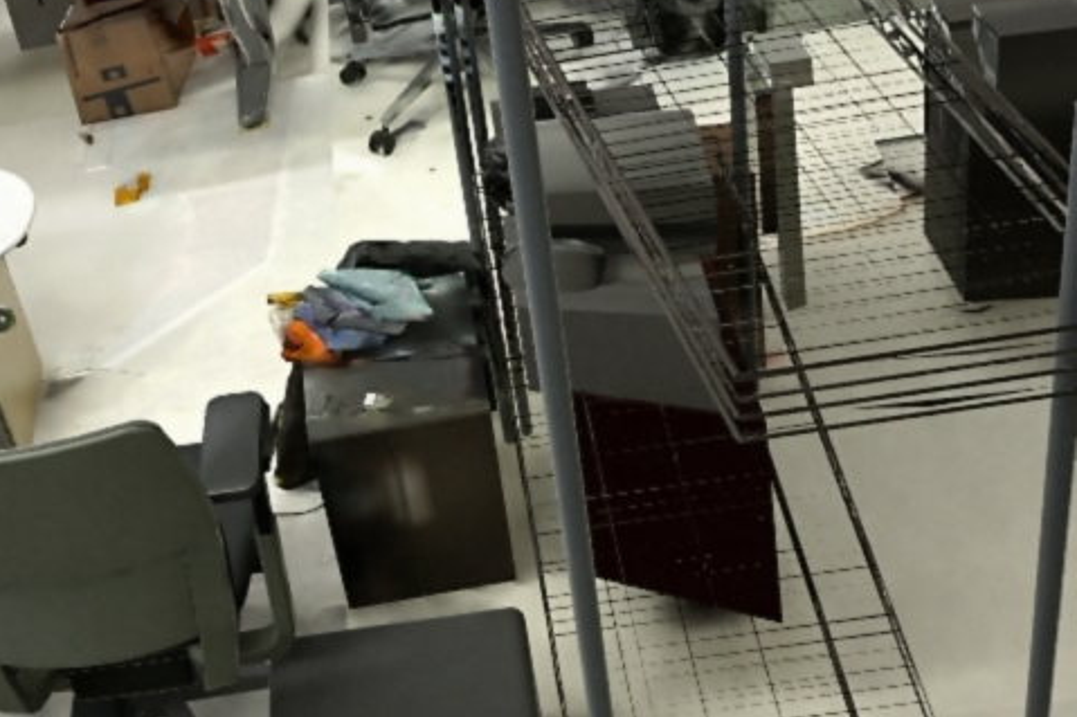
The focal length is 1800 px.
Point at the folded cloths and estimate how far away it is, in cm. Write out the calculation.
Pixel: (376, 300)
Opposite edges: (274, 334), (418, 286)
Size in the image = √((418 − 274)² + (334 − 286)²) = 152 px
Actual size ≈ 29.8 cm
Depth = focal length × actual size ÷ size in the image = 1800 × 29.8 ÷ 152 = 352.9 cm
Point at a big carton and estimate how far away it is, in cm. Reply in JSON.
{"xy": [118, 46], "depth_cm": 500.6}
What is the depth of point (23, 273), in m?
4.63
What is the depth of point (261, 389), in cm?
409.6
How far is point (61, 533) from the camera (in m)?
2.63
